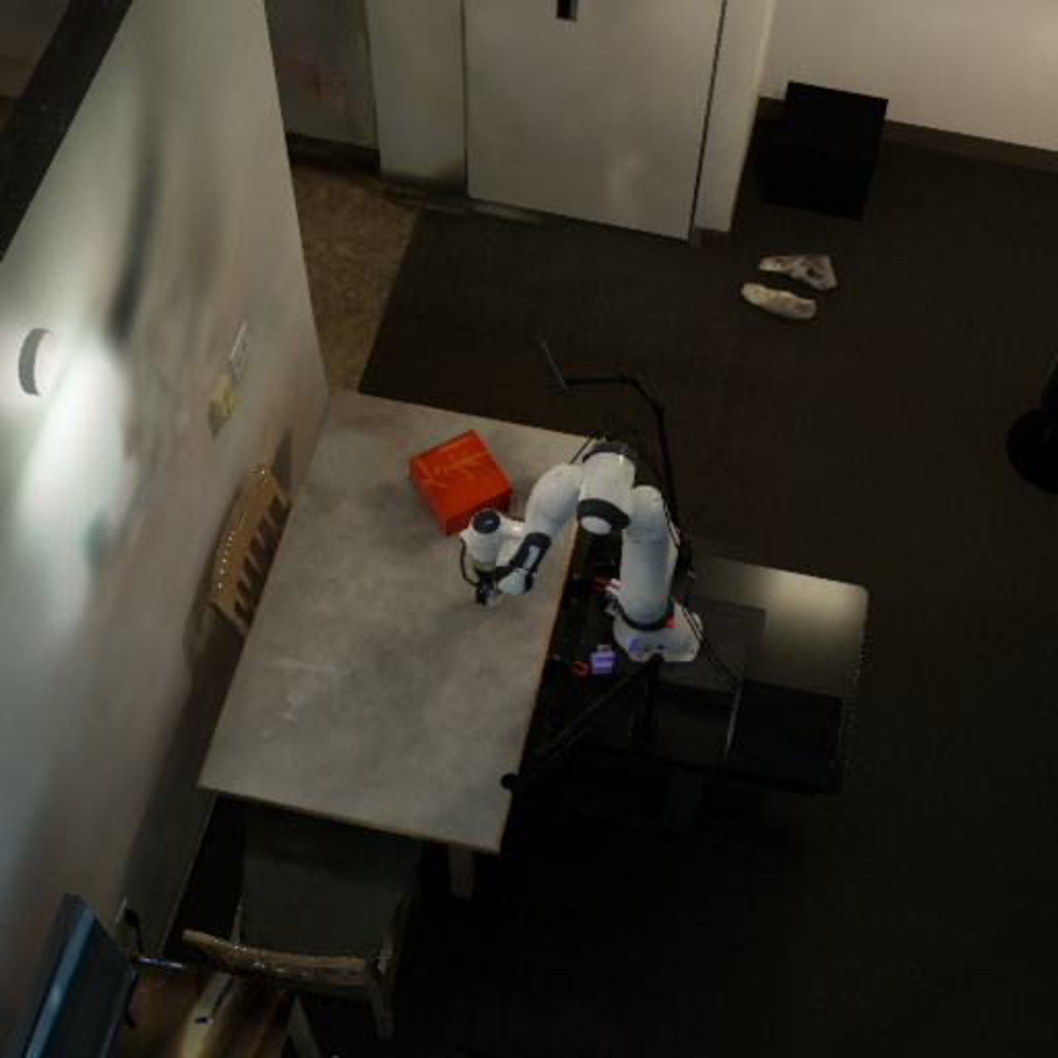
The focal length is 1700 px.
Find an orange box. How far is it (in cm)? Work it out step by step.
Pixel: (472, 478)
Endpoints: (424, 502), (498, 467)
Span in pixels = sqrt((498 - 424)^2 + (502 - 467)^2) = 82 px
Physical span ≈ 21.5 cm
Depth = focal length * physical span / span in pixels = 1700 * 21.5 / 82 = 445.7 cm
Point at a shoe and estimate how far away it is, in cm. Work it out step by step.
Pixel: (784, 304)
Endpoints: (742, 293), (815, 311)
Span in pixels = sqrt((815 - 742)^2 + (311 - 293)^2) = 75 px
Physical span ≈ 25.7 cm
Depth = focal length * physical span / span in pixels = 1700 * 25.7 / 75 = 582.5 cm
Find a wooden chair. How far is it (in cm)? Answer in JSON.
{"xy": [259, 503], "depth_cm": 445.8}
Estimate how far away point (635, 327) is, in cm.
580.5
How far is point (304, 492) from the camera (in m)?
4.58
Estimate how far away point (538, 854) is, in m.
4.87
